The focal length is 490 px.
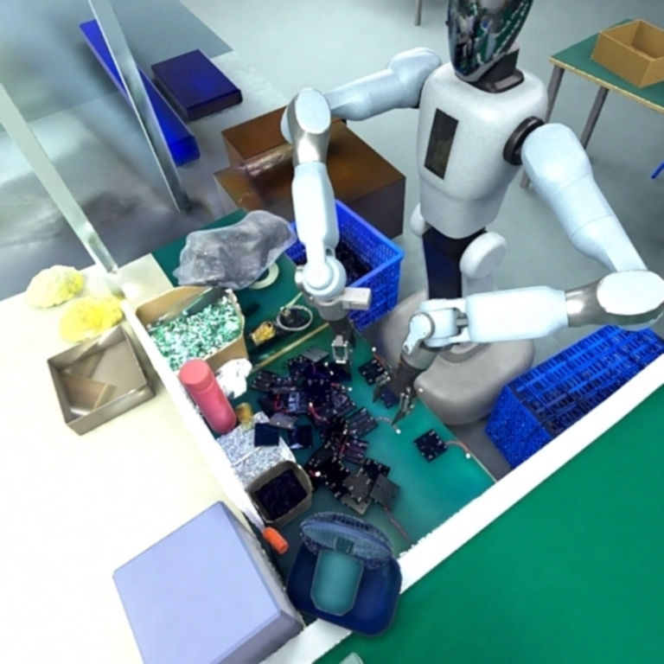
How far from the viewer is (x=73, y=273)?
1.596 m

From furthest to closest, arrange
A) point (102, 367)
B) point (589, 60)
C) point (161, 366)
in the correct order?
point (589, 60), point (102, 367), point (161, 366)

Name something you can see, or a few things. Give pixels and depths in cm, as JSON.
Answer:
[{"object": "small olive box", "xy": [283, 493], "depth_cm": 113.6}, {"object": "lavender box", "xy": [223, 619], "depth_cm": 75.5}, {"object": "blue desk fan", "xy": [347, 577], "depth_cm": 87.0}, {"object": "battery holder", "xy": [264, 440], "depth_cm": 120.3}, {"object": "open box", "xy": [92, 392], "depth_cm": 136.2}]

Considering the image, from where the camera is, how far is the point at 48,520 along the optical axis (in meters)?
1.167

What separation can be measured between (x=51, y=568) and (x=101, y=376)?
501 millimetres

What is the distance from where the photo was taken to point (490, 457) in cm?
190.8

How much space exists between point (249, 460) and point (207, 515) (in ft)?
1.141

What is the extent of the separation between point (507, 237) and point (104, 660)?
242.5 cm

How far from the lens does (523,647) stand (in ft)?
3.112

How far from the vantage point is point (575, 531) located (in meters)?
1.062

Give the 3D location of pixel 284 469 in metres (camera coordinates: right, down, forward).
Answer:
(-0.115, 0.337, 1.189)

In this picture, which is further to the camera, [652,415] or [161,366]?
[652,415]

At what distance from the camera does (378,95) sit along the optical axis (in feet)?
3.690

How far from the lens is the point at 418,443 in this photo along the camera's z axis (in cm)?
120.7

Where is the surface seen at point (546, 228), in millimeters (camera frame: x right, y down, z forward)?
(1150, -553, 2602)

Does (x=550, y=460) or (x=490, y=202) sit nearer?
(x=550, y=460)

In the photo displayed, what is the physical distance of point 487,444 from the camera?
1939 millimetres

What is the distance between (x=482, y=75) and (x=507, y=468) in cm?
142.6
